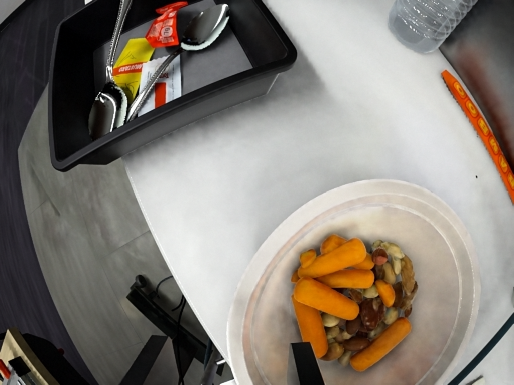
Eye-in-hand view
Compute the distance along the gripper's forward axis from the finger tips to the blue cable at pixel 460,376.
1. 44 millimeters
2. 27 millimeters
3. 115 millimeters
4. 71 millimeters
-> 1.
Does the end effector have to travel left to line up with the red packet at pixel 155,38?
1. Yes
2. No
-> 1.
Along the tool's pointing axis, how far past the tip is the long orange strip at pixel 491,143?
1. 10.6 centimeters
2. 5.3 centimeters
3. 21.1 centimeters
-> 1.
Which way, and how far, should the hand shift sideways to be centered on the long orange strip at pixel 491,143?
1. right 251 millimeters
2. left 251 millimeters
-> 1.
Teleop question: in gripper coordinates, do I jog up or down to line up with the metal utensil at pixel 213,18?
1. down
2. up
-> 2.
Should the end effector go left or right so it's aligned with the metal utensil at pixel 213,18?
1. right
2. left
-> 2.
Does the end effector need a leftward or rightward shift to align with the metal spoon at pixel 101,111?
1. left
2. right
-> 1.
